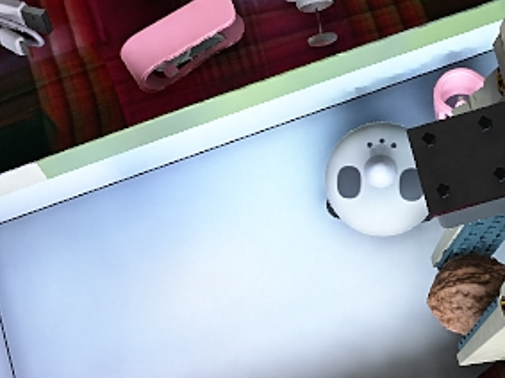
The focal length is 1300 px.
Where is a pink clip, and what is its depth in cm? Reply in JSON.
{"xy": [204, 22], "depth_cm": 53.4}
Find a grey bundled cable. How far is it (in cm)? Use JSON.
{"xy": [41, 24], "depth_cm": 55.3}
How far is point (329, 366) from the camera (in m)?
0.489
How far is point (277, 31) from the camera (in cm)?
55.2
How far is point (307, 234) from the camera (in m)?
0.511
